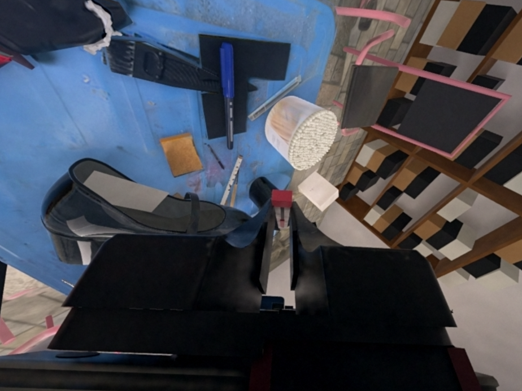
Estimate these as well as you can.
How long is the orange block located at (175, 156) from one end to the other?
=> Around 54 millimetres, longest side.
